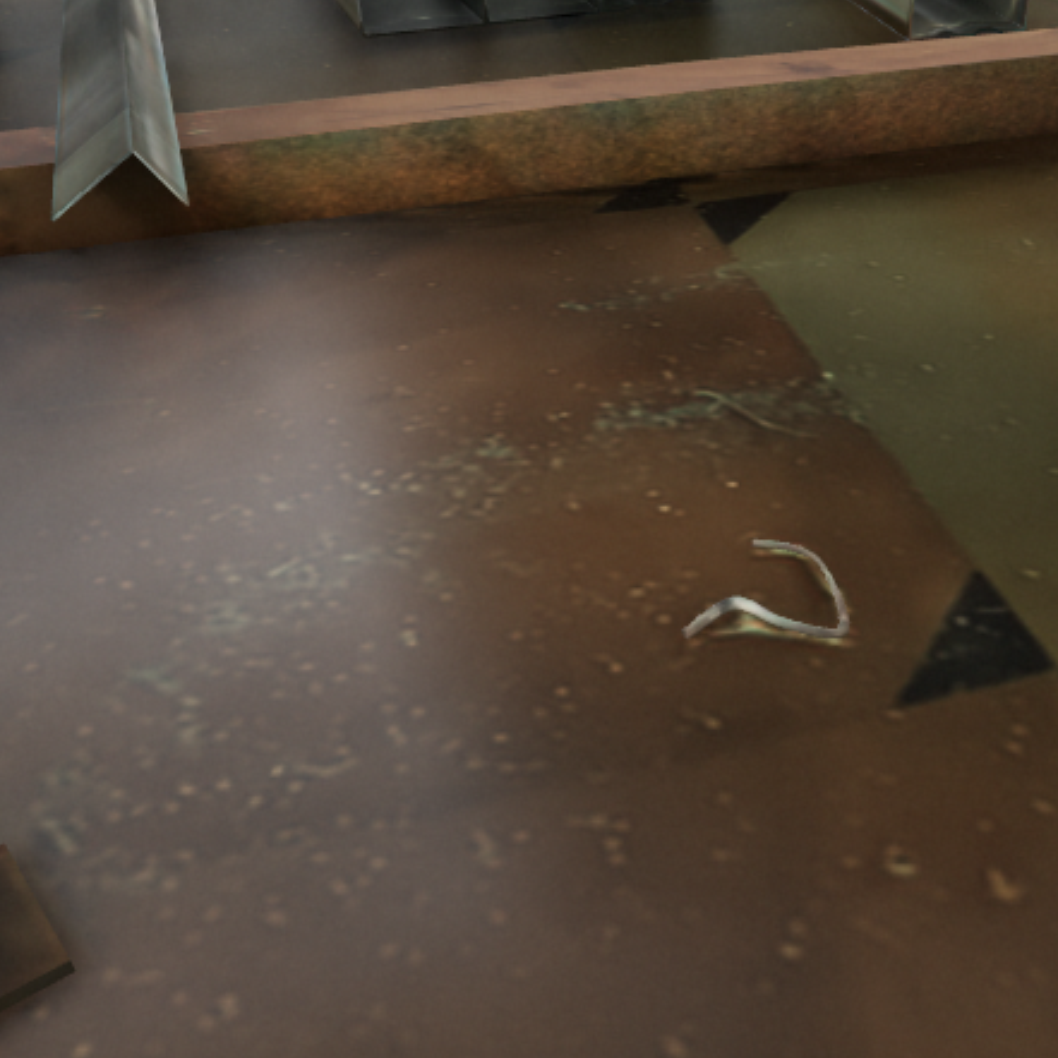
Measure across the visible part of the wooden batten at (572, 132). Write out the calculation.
Real size ~ 5.0 cm
Endpoints: (566, 74), (579, 187)
Apparent size = sqrt((579 - 566)**2 + (187 - 74)**2) = 114 px
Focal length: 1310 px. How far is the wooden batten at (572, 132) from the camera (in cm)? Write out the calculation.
Distance = focal length * real size / apparent size = 1310 * 5.0 / 114 = 57.5 cm
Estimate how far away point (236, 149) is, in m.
0.499
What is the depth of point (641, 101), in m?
0.540
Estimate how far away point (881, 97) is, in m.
0.574
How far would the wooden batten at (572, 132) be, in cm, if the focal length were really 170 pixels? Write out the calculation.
Distance = focal length * real size / apparent size = 170 * 5.0 / 114 = 7.5 cm
